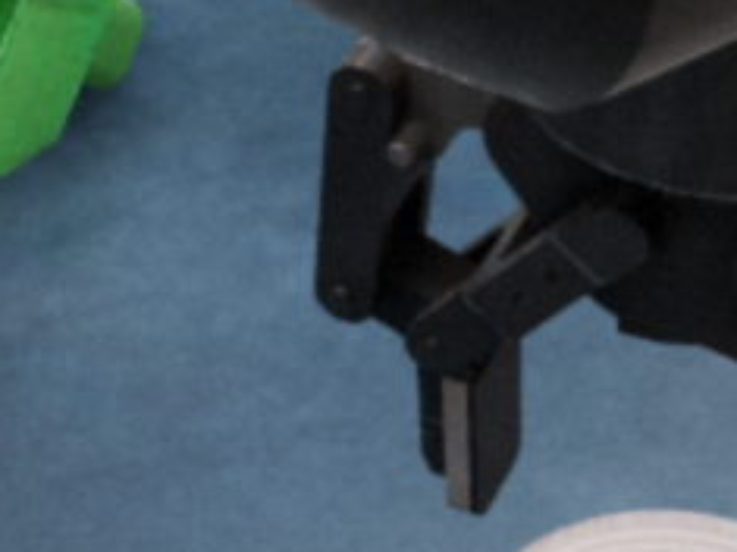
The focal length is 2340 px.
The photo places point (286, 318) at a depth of 627 millimeters.
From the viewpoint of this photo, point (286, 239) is 651 millimeters away.
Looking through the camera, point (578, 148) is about 351 millimeters away.
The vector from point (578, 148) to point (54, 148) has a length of 359 millimeters.
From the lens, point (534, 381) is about 603 millimeters away.
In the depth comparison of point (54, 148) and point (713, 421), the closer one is point (713, 421).
